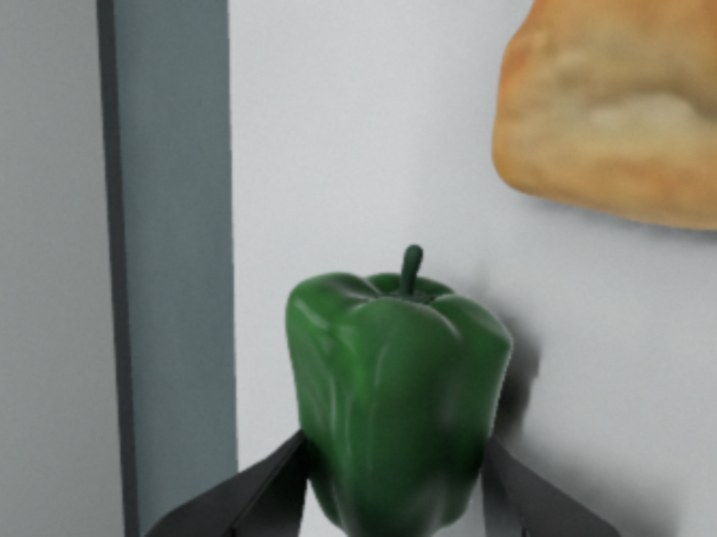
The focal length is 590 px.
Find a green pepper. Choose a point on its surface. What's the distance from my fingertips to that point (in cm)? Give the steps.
Where the fingertips would meet: pixel (398, 444), depth: about 20.4 cm
Green pepper: pixel (413, 415), depth: about 15.4 cm
Ahead = object depth - fingertip depth = 15.4 - 20.4 = -5.0 cm
Right of the fingertips: about 0.6 cm
Down from the fingertips: about -2.0 cm
Distance = sqrt(ahead^2 + right^2 + down^2) = sqrt((-5.0)^2 + 0.6^2 + (-2.0)^2) = 5.4 cm
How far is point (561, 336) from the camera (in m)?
0.190
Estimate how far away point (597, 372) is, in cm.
18.1
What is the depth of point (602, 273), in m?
0.177
